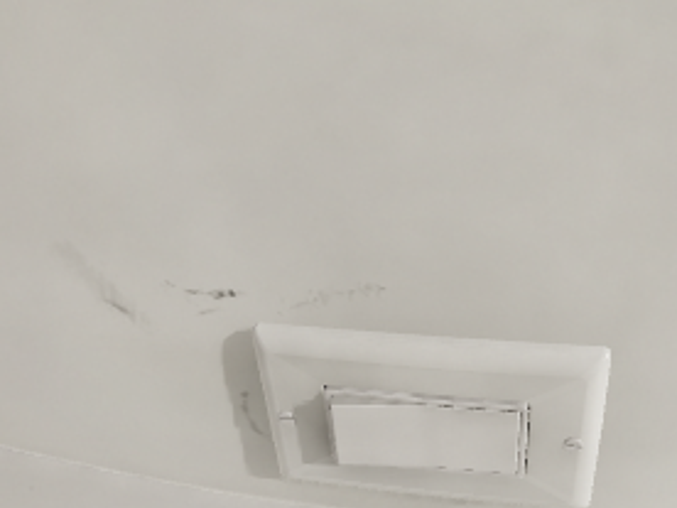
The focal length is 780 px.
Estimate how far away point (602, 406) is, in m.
0.231
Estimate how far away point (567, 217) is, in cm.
20.8
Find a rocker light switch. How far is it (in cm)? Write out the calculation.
Pixel: (428, 442)
Edge pixels: (334, 428), (517, 444)
Apparent span = sqrt((517 - 334)**2 + (444 - 428)**2) = 184 px
True span ~ 6.0 cm
Depth = focal length * true span / apparent span = 780 * 6.0 / 184 = 25.4 cm
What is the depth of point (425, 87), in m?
0.201
